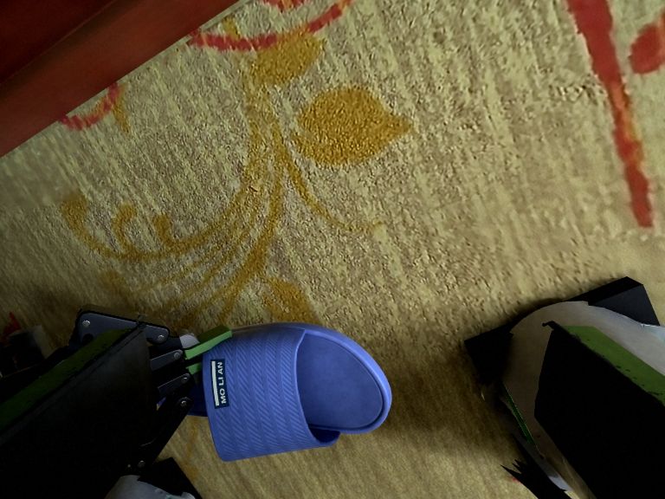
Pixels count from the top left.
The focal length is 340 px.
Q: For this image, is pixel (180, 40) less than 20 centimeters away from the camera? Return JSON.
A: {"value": false}
